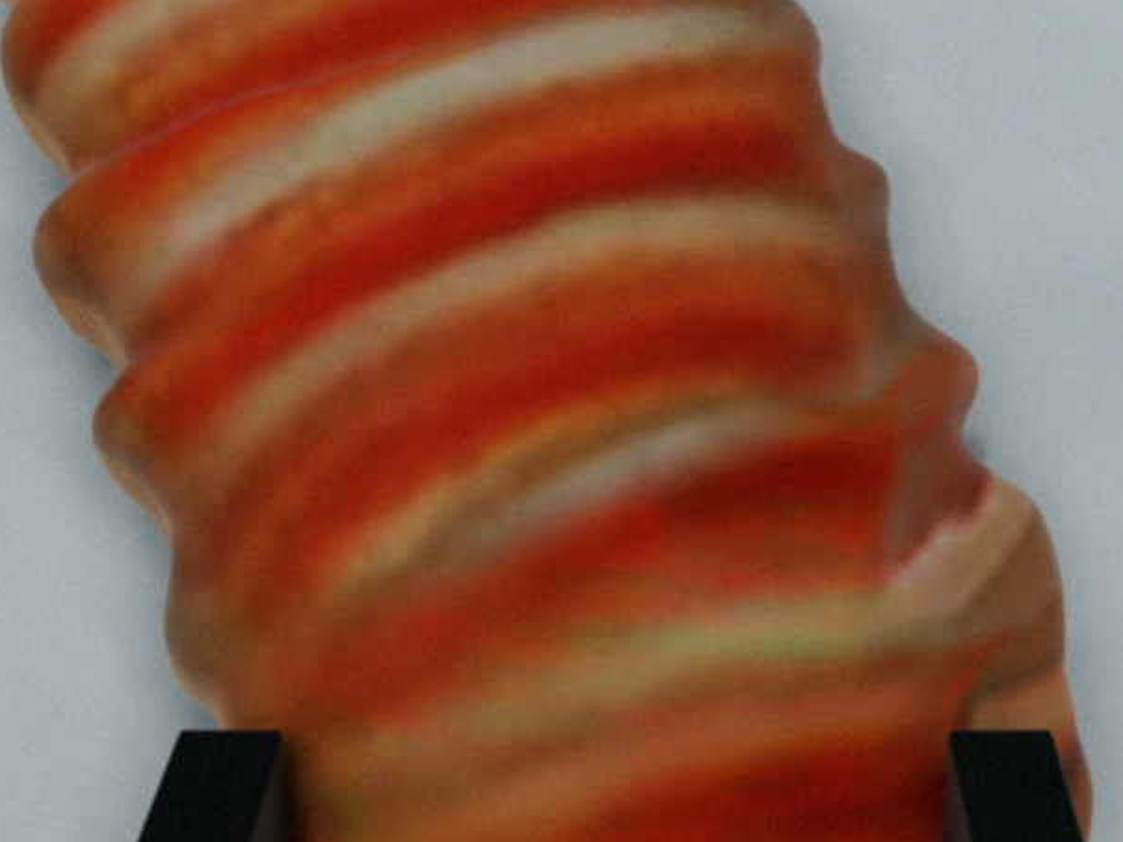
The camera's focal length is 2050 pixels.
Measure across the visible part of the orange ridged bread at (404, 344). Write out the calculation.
Physical span: about 6.3 cm
Opposite edges: (108, 472), (856, 150)
Span in the image = sqrt((856 - 108)^2 + (472 - 150)^2) = 814 px
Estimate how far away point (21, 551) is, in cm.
16.9
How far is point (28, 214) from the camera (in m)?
0.185
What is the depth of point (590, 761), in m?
0.133
